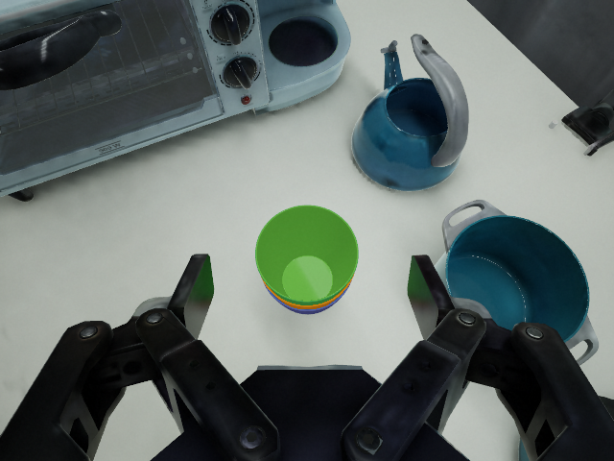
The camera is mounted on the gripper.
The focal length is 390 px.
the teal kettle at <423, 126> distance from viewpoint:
18.6 in
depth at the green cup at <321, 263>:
14.6 in
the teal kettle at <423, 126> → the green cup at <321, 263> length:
8.9 in
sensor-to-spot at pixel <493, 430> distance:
13.6 in
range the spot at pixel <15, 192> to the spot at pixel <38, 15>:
8.6 in
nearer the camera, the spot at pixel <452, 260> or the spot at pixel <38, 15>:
the spot at pixel <38, 15>
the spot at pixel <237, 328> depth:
15.0 in
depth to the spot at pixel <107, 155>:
16.4 in
